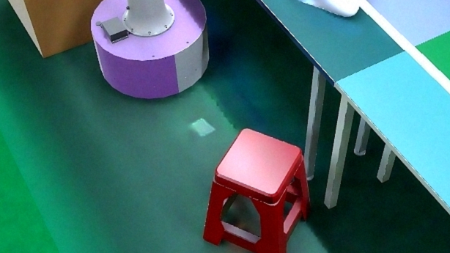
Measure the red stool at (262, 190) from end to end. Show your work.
Actual size ~ 48.0 cm
Edges: (238, 245), (284, 141)
Size in pixels = sqrt((284 - 238)**2 + (245 - 141)**2) = 114 px
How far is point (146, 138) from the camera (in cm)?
323.3
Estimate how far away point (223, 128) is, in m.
3.246
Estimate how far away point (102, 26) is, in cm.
320.9
